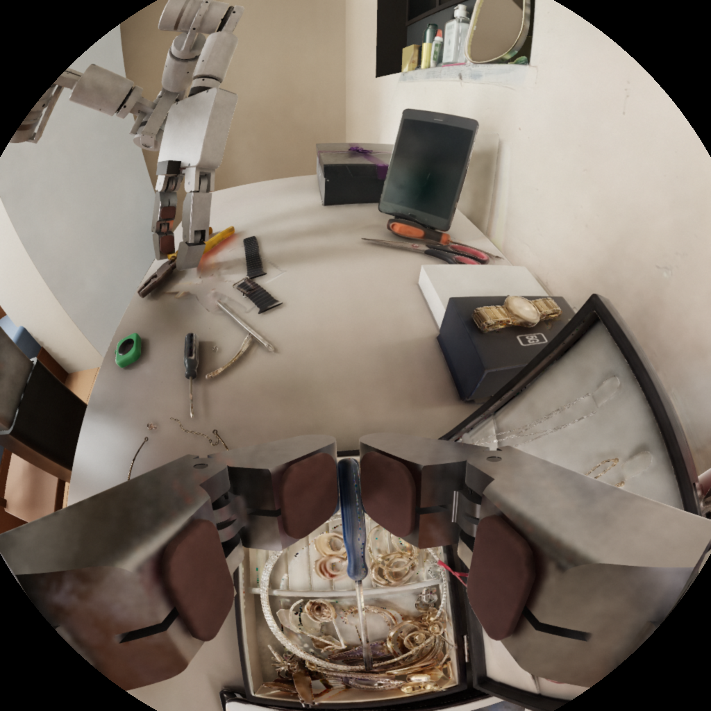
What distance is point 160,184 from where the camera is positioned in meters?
0.33

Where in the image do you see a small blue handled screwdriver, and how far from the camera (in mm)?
[349,470], 122 mm

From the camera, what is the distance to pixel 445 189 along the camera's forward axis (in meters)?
0.38

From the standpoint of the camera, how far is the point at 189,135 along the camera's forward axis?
0.878ft

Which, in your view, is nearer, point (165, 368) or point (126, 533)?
point (126, 533)

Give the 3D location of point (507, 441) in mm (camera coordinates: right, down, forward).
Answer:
(89, 50, 142)

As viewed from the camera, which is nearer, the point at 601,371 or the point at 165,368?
the point at 601,371

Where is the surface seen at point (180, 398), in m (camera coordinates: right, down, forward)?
(-0.185, 0.045, 0.254)

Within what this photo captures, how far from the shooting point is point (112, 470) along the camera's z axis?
0.646 ft

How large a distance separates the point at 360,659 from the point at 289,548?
0.346ft

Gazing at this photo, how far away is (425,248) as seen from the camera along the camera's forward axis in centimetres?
41.1

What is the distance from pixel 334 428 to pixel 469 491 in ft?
0.57

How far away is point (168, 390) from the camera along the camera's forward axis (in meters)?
0.26

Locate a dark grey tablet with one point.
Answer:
(412,168)

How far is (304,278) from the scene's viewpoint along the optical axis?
0.37m

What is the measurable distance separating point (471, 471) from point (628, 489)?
79mm

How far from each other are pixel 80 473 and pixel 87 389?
151.1 cm

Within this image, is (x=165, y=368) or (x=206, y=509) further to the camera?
(x=165, y=368)

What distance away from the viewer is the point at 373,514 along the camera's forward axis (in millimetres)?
98
